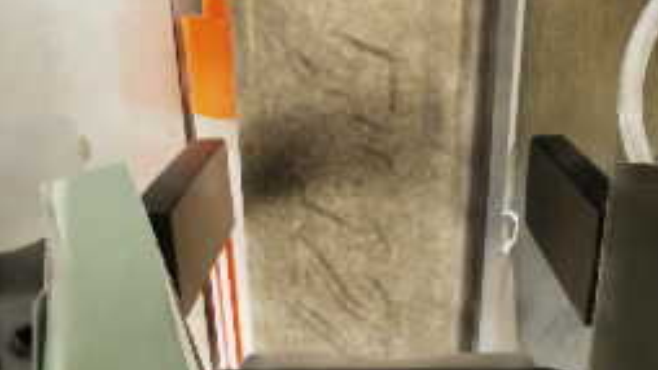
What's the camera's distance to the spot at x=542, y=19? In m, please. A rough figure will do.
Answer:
It's about 0.91 meters away.
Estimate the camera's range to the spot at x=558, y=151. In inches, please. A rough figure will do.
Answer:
I'd estimate 4 inches.
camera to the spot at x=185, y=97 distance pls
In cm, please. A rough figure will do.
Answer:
Its depth is about 15 centimeters.
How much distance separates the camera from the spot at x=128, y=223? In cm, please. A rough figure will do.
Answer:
I'd estimate 6 centimeters.
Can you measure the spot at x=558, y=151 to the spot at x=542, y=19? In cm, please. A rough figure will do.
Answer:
Around 92 centimeters.
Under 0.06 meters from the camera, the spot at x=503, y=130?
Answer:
No.
